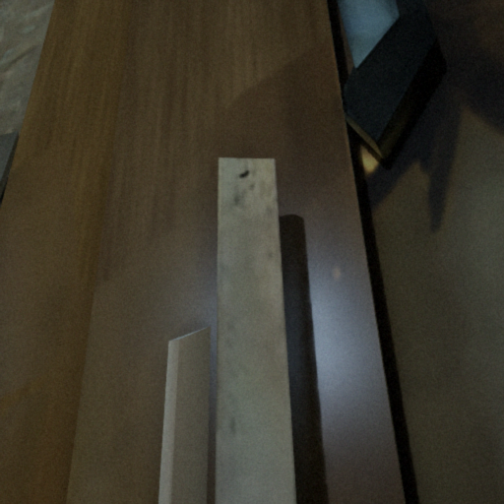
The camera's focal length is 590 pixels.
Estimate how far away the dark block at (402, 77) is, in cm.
25.4
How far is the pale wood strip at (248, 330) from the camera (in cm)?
17.1
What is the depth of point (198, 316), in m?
0.216
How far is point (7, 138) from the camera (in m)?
0.360
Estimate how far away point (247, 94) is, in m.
0.269
